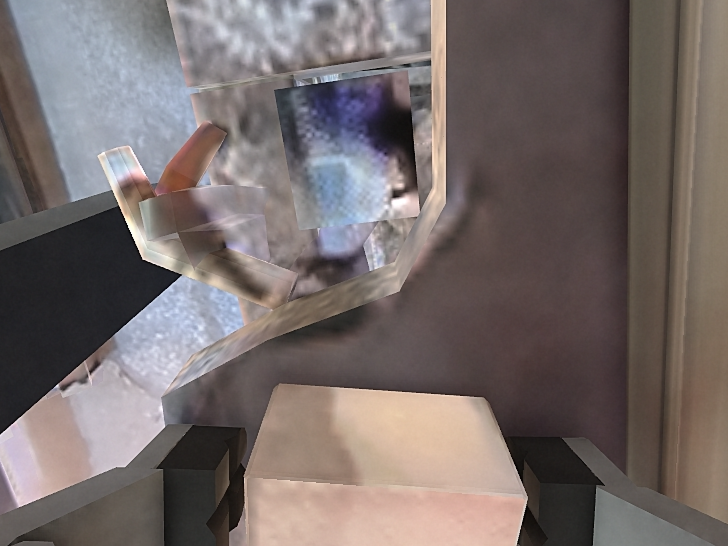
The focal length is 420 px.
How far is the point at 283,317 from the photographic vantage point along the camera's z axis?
8.4 centimetres

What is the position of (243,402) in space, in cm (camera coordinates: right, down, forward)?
(-2.4, 2.5, 8.3)

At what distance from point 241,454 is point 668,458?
0.240 ft

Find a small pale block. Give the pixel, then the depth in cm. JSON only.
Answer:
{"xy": [393, 507], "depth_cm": 6.2}

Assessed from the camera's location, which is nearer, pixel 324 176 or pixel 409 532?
pixel 409 532

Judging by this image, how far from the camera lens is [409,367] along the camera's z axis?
79 mm

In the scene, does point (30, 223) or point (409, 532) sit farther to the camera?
point (30, 223)

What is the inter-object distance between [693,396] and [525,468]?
0.03 meters

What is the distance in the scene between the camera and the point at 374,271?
0.286 feet

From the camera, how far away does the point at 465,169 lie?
0.07 metres

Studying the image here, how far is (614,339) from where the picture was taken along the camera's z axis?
0.251 feet

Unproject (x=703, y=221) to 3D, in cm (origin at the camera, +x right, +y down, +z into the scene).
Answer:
(5.1, -0.8, 6.5)

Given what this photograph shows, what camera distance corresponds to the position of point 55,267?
1.356 feet

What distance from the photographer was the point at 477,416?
0.07 metres

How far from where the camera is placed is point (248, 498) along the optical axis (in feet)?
0.20

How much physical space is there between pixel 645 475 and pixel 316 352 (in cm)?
6.2

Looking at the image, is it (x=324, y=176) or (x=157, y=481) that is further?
(x=324, y=176)

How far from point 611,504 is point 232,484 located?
0.204ft
